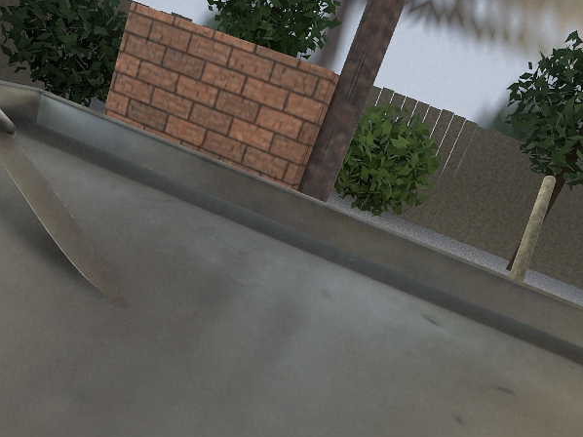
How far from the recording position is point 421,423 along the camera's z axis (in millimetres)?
106

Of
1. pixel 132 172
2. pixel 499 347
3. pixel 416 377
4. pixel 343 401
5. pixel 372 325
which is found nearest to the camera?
pixel 343 401

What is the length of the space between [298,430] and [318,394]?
0.016 m

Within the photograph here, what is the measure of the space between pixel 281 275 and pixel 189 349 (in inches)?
2.92

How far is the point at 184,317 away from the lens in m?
0.114

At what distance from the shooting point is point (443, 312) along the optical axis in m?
0.203

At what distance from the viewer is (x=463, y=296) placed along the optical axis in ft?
0.807

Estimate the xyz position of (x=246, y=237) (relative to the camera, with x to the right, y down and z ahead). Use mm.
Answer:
(-22, 9, 204)

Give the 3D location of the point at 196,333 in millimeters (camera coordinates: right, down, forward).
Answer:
(-25, 30, 108)

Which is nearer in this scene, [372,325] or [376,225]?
[372,325]

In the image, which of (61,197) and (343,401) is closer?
(343,401)

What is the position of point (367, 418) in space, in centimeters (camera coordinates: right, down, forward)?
(1.8, 4.8, 9.9)

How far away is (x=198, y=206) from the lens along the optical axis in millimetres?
227

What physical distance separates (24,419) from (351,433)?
2.51 inches

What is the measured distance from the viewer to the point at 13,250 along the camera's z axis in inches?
4.53

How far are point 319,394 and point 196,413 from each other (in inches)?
1.30

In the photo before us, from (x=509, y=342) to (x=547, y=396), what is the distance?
0.046 metres

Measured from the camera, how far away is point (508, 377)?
155 millimetres

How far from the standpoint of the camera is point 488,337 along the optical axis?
192 mm

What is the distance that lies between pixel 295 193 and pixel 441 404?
166 millimetres

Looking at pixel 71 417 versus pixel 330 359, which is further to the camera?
pixel 330 359

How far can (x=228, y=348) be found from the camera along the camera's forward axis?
0.351 ft

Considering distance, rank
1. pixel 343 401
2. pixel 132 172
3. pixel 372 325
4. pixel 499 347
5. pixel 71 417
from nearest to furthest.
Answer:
pixel 71 417 < pixel 343 401 < pixel 372 325 < pixel 499 347 < pixel 132 172
